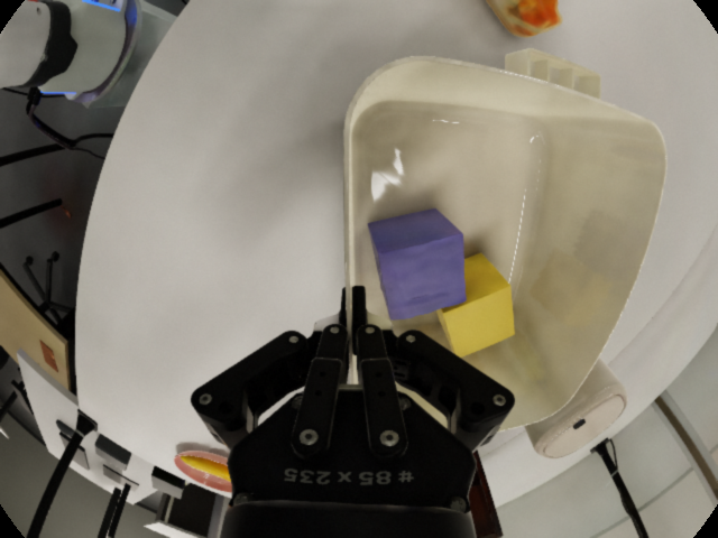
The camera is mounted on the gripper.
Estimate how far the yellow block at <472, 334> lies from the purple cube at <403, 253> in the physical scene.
It comes to 102 mm.
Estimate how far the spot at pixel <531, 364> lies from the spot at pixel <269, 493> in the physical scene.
It comes to 267 mm.
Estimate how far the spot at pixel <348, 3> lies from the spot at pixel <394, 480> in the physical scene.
It comes to 297 mm.
